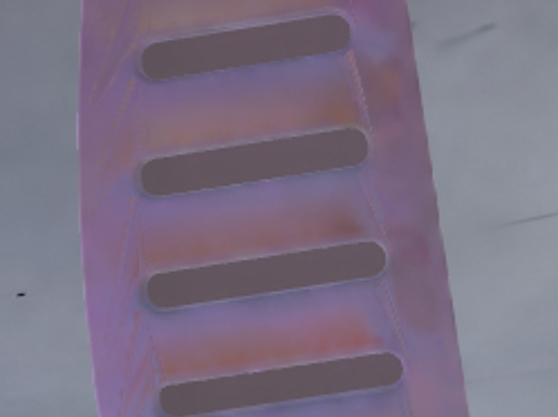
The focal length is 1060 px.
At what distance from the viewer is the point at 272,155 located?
16.6 cm

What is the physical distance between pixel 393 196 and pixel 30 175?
0.290 m

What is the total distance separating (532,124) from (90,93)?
0.357m

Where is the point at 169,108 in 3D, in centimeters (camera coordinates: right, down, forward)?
(-1.6, -1.5, 15.9)

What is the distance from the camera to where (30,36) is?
1.160ft

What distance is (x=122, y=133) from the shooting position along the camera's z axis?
0.524 feet

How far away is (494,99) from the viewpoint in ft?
1.503

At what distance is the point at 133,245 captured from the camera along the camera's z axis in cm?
16.1

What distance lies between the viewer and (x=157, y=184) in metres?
0.168

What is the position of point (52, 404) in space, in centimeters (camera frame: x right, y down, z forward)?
(-13.3, 11.6, 63.7)

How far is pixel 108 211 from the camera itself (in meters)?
0.161

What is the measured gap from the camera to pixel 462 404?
15.8 centimetres

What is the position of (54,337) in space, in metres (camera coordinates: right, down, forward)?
(-0.115, 0.067, 0.557)

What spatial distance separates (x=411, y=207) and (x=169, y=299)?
4.1 centimetres

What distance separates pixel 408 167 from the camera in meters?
0.156
